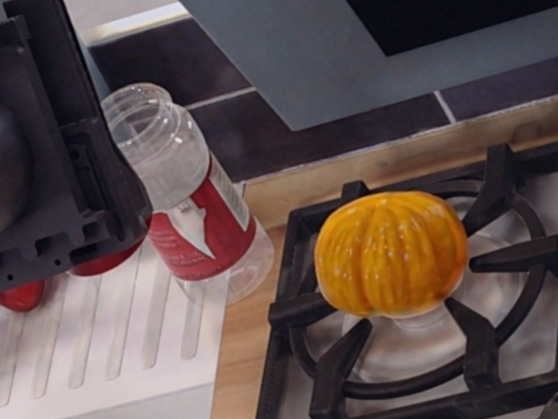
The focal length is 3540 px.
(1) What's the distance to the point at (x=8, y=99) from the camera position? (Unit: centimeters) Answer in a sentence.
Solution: Along the camera's viewing axis, the point at (x=8, y=99) is 129cm out.
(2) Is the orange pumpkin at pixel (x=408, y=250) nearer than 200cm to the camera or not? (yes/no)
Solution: yes
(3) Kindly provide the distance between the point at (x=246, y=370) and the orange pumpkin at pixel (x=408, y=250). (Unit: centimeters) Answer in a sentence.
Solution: The actual distance between the point at (x=246, y=370) and the orange pumpkin at pixel (x=408, y=250) is close to 12cm.
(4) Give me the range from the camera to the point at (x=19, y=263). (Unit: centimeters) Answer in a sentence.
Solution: Looking through the camera, the point at (x=19, y=263) is about 130cm away.
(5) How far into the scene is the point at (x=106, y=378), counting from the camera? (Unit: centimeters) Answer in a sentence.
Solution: The range from the camera to the point at (x=106, y=378) is 150cm.
